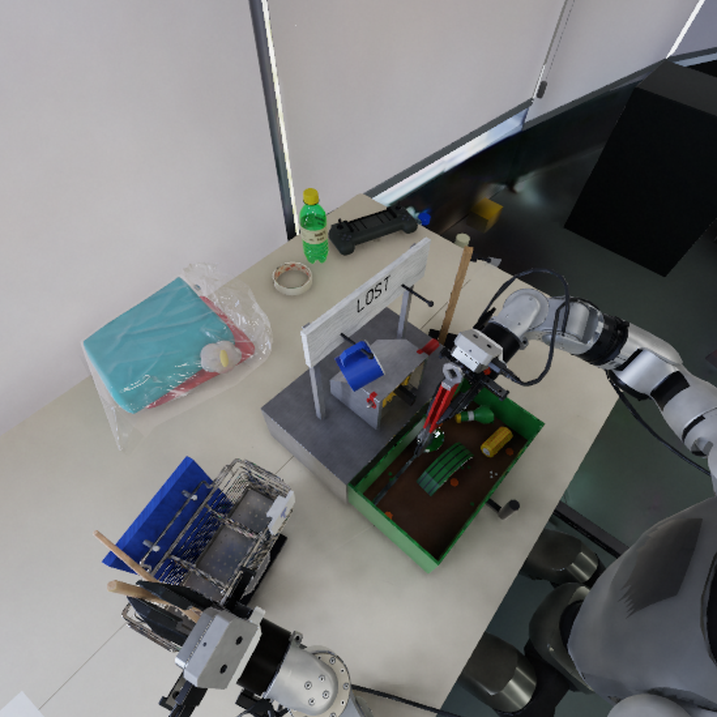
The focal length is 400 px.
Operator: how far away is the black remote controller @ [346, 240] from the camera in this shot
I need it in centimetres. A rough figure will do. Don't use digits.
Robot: Ninety-seven centimetres
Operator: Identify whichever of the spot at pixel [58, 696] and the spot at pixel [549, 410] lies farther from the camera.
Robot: The spot at pixel [549, 410]
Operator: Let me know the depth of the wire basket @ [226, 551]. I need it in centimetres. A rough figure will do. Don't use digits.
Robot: Fifty-five centimetres
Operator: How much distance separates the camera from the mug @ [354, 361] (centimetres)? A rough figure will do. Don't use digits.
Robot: Forty-nine centimetres
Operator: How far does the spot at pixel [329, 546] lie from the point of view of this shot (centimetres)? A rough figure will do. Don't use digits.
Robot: Fifty-nine centimetres
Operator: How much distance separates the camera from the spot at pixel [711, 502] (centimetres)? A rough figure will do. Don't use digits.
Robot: Thirty-six centimetres
